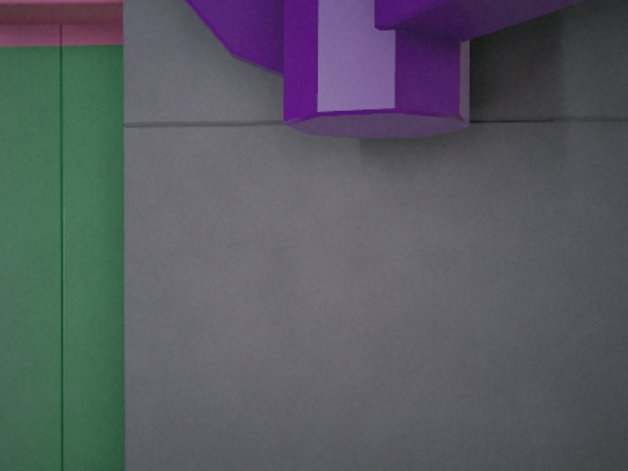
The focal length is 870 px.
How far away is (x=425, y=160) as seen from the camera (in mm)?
82

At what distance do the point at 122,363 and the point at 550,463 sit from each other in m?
0.048

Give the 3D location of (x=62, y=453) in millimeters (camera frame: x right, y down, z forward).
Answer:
(-29, 25, 100)

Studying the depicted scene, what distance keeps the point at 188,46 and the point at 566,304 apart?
0.043m

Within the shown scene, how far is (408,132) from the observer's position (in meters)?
0.074

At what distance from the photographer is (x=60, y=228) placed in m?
0.100

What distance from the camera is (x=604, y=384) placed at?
82mm

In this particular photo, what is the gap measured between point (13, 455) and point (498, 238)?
0.060 m

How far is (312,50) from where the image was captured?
0.217ft

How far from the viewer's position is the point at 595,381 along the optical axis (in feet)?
0.269

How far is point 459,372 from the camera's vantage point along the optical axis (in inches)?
3.23

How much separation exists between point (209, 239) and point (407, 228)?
19mm

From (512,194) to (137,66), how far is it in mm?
37

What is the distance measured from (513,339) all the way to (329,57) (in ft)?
0.110

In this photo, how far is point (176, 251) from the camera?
3.24 inches

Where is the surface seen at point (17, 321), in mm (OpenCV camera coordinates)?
(-34, 10, 100)

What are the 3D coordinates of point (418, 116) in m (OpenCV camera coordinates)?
(0.008, -0.009, 0.065)

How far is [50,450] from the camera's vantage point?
99 millimetres
